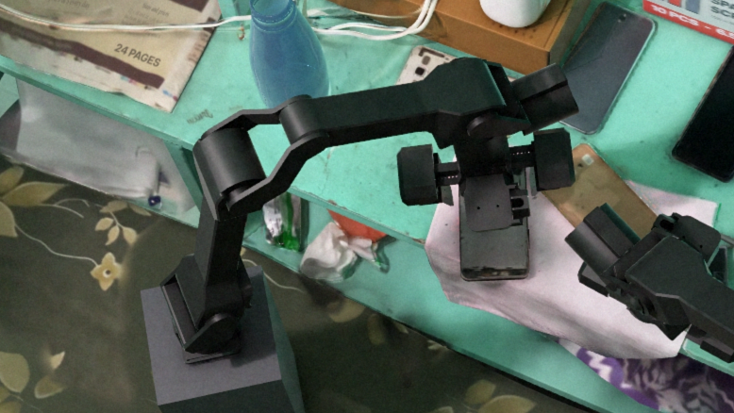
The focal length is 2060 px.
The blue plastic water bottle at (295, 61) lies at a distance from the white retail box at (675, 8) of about 0.46 m.
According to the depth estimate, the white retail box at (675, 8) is 2.39 m from the camera.
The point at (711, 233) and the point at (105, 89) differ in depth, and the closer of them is the point at (711, 233).
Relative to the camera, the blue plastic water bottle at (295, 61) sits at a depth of 2.28 m.
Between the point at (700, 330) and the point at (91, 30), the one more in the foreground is the point at (700, 330).
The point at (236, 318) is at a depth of 2.20 m.
